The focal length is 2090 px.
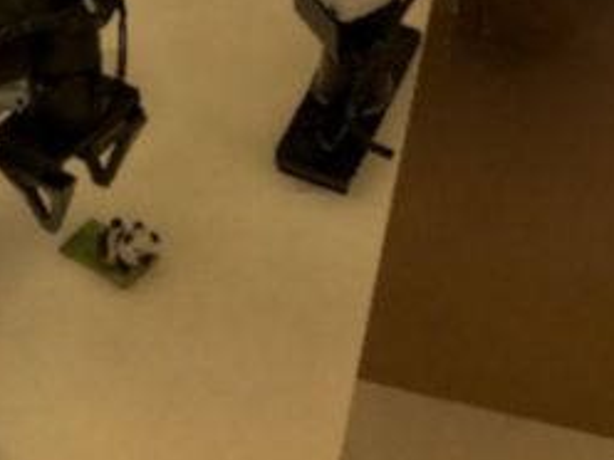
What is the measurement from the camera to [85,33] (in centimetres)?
150.7

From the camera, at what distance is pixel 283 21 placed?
6.210 feet

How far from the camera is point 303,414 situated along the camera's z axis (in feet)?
5.325

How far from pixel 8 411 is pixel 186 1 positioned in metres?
0.474

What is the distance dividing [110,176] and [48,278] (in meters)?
0.100

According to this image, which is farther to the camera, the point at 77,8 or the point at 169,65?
the point at 169,65

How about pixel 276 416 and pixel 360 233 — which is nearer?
pixel 276 416

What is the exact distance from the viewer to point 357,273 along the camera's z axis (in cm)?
171.7

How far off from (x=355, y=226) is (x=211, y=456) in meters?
0.261

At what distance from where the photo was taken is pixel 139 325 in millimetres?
1660

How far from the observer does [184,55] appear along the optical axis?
6.076 ft

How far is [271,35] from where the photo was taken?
187.9 centimetres

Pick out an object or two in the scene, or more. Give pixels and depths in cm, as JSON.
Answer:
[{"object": "black white panda figurine", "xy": [125, 246], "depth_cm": 166.0}]

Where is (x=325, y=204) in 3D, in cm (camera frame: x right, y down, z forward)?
(1.6, -2.2, 176.0)

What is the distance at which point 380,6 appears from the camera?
5.505 ft

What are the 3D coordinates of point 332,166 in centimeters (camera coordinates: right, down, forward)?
(2.2, -5.3, 175.2)

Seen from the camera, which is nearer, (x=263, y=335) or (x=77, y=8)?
(x=77, y=8)

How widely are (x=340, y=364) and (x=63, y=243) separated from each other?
0.249 metres
